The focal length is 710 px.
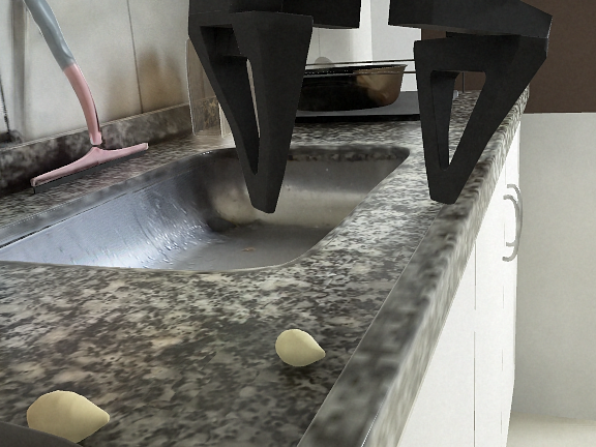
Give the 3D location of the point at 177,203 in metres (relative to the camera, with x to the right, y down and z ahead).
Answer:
(-0.172, -0.029, 1.022)

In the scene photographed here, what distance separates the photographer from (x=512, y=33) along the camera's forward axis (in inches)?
11.12

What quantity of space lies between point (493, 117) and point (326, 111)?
3.566 ft

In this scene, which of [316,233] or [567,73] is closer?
[316,233]

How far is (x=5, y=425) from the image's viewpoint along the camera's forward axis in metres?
0.19

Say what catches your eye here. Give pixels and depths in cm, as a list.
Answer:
- garlic clove [298, 352]: 37.2 cm

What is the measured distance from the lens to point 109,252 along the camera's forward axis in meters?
0.87

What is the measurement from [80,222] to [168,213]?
19.4 cm

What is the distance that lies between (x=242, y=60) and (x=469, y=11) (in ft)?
0.29

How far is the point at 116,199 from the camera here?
0.88 m

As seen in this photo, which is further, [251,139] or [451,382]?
[451,382]

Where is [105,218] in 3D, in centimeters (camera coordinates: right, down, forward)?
(-23.2, -0.6, 86.1)

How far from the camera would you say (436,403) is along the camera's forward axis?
0.56 metres

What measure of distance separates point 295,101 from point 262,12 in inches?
1.37

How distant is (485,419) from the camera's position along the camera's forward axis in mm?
1028

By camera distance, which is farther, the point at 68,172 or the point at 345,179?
the point at 345,179

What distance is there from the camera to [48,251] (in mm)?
771

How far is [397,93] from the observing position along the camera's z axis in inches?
55.36
